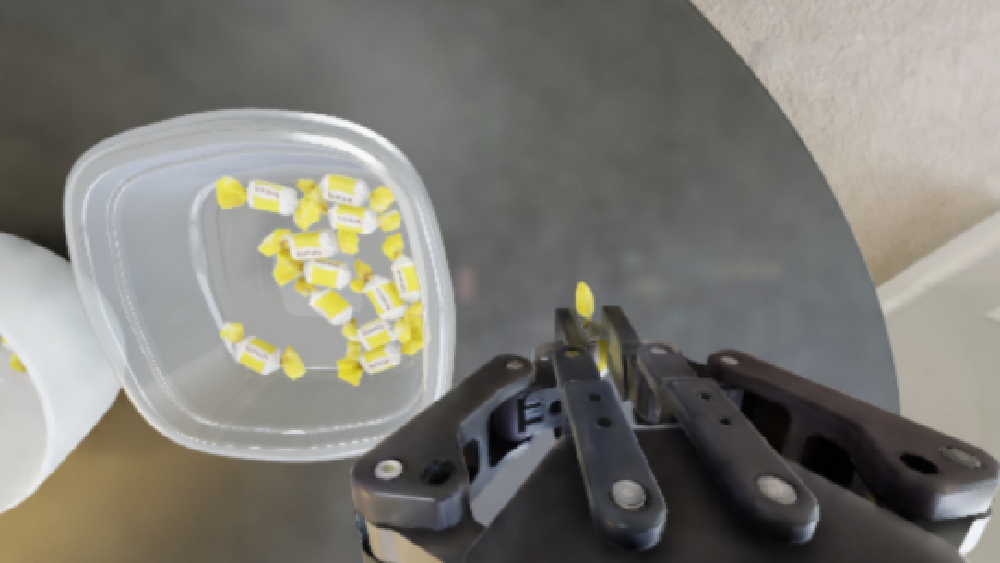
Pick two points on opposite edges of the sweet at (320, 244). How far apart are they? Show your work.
Actual size ≈ 5.6 cm
Opposite edges: (260, 244), (357, 244)
Size in pixels = 357 − 260 = 97 px
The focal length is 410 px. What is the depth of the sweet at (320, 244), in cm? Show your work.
Distance = focal length × actual size / size in pixels = 410 × 5.6 / 97 = 23.7 cm
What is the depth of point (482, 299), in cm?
25.2
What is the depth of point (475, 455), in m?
0.104
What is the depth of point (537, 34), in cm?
20.7
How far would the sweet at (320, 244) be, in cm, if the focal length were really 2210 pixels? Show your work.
Distance = focal length × actual size / size in pixels = 2210 × 5.6 / 97 = 127.6 cm
